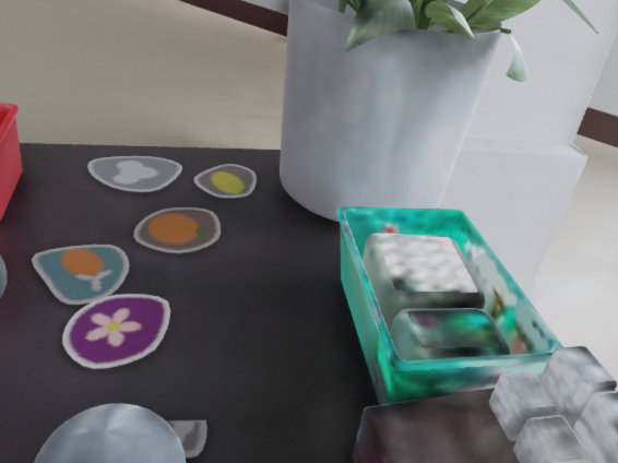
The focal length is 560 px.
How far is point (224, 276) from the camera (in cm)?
38.0
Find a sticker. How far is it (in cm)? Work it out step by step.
Pixel: (220, 181)
Edges: (194, 180), (256, 180)
Apparent size = 256 - 194 = 62 px
Physical size ~ 5.3 cm
Depth = focal length * physical size / apparent size = 560 * 5.3 / 62 = 47.9 cm
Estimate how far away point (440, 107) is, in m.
0.401
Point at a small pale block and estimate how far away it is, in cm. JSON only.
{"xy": [545, 450], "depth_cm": 22.5}
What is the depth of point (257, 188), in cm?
48.8
